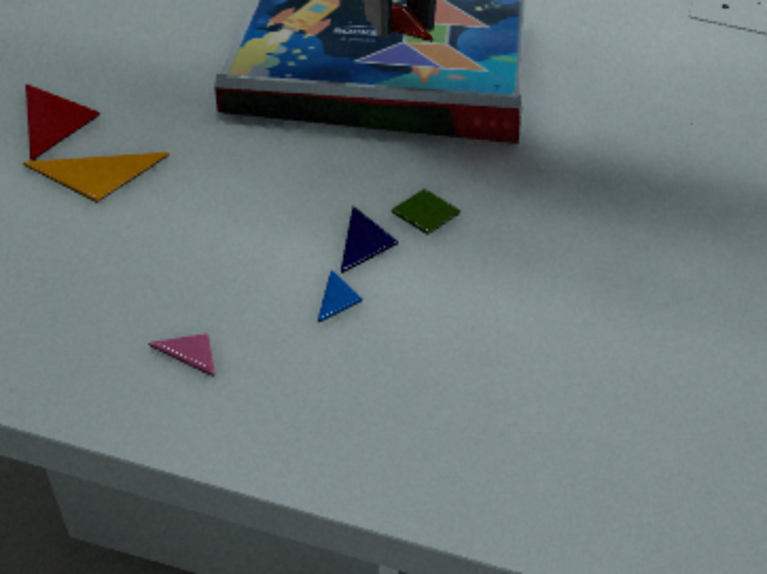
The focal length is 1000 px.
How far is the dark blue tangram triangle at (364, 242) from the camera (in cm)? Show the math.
Actual size ≈ 2.5 cm
Opposite edges: (347, 239), (392, 247)
Size in the image = √((392 - 347)² + (247 - 239)²) = 46 px
Depth = focal length · actual size / size in the image = 1000 · 2.5 / 46 = 54.3 cm
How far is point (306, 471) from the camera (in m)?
0.46
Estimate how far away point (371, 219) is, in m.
0.59
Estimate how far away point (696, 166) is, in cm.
66.6
